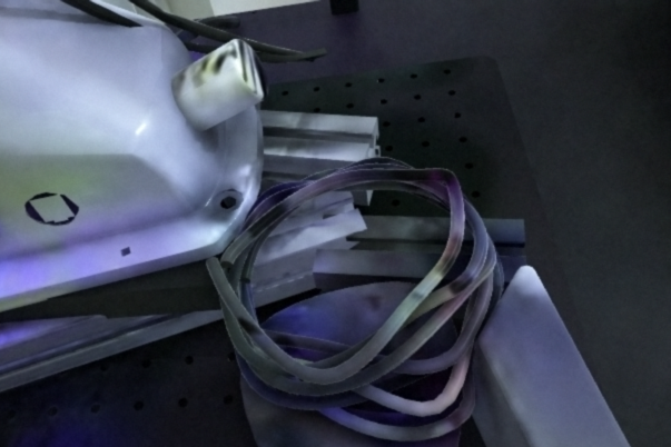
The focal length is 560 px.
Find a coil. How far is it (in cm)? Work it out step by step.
Position in the image: (234, 262)
Edge pixels: (324, 171), (409, 440)
Size in pixels = sqrt((409 - 324)^2 + (440 - 171)^2) = 282 px
Actual size: about 12.4 cm
Depth = focal length * actual size / size in pixels = 560 * 12.4 / 282 = 24.6 cm
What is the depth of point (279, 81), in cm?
47.6
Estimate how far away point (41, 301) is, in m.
0.281
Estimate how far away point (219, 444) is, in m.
0.288
